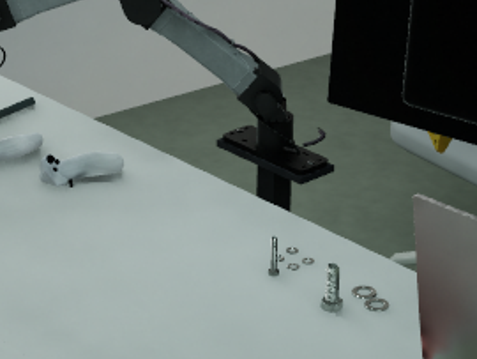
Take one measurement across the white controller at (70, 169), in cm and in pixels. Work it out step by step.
Actual size ~ 13.9 cm
Opposite edges: (40, 171), (123, 167)
Size in the image = sqrt((123 - 40)**2 + (171 - 167)**2) = 83 px
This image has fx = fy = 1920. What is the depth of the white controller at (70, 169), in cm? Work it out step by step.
Depth = focal length * actual size / size in the image = 1920 * 13.9 / 83 = 321.5 cm
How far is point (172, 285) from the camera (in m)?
2.869
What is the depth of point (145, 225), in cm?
305.3
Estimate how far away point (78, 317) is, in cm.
277.5
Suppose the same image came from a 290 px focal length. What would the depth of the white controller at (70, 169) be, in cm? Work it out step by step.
Depth = focal length * actual size / size in the image = 290 * 13.9 / 83 = 48.6 cm
